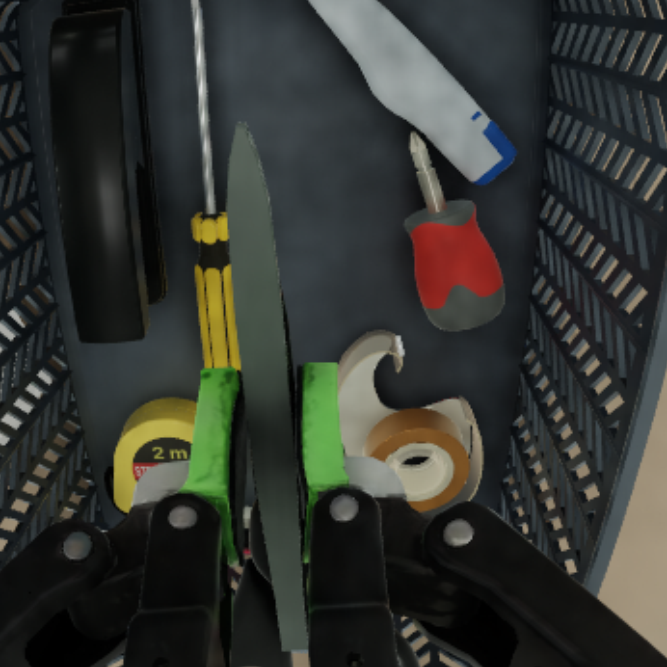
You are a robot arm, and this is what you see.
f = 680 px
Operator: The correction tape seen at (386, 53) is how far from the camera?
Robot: 9.0 in.
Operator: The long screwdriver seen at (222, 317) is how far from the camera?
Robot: 10.7 in.
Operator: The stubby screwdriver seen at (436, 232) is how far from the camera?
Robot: 9.7 in.
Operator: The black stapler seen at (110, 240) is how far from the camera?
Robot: 8.9 in.
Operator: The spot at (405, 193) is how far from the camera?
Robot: 10.6 in.
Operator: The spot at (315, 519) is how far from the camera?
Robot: 4.2 in.
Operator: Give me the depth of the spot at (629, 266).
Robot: 7.2 in.
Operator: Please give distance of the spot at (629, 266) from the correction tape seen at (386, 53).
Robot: 4.5 in.
